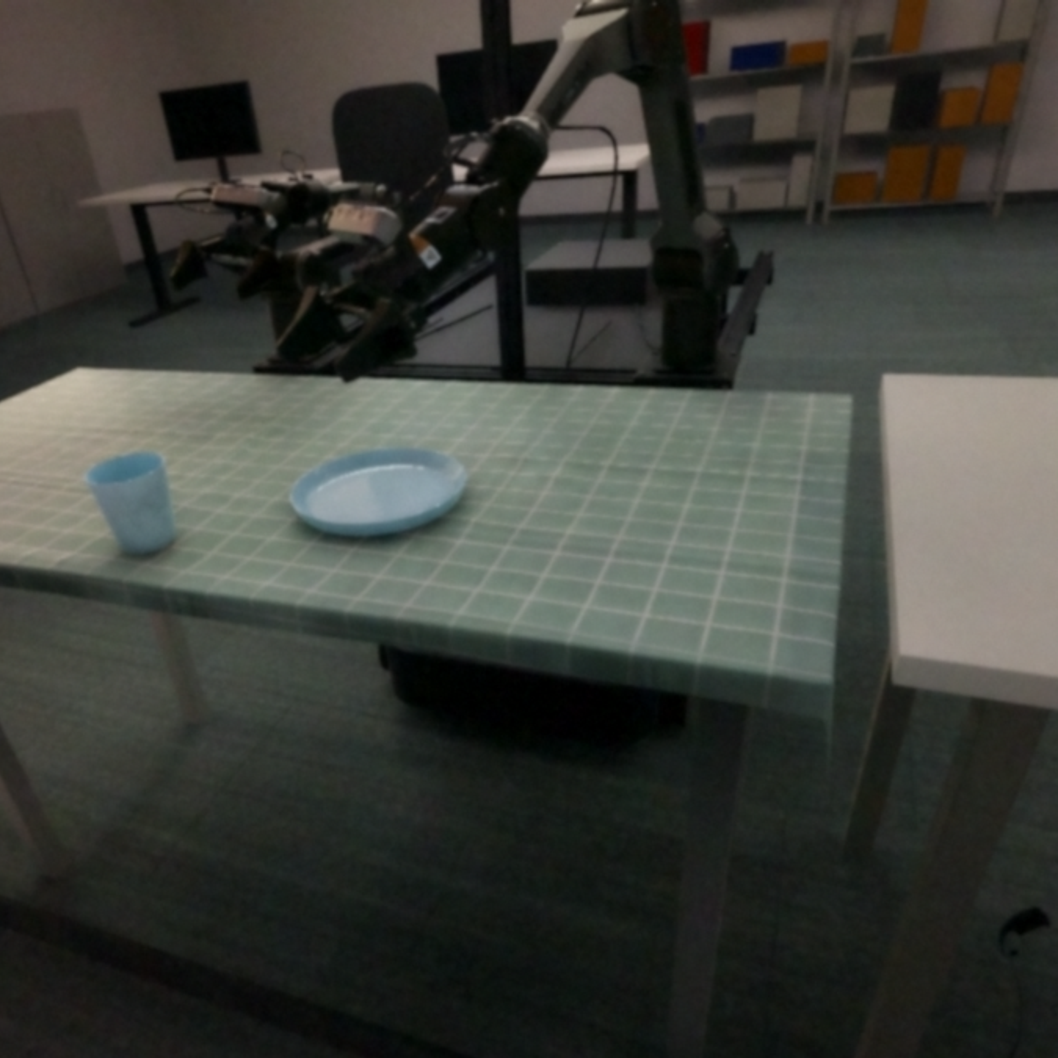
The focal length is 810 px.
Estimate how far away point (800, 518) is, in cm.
73.3
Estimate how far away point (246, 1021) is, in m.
1.179
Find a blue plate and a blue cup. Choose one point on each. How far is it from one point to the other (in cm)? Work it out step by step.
Blue plate: at (355, 505), depth ≈ 84.1 cm
Blue cup: at (143, 507), depth ≈ 77.5 cm
Difference across the image ≈ 19.5 cm
Depth difference = 84.1 - 77.5 = 6.6 cm
Straight-line distance = sqrt(difference across the image^2 + depth difference^2) = sqrt(19.5^2 + 6.6^2) = 20.6 cm
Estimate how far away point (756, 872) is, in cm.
130.2
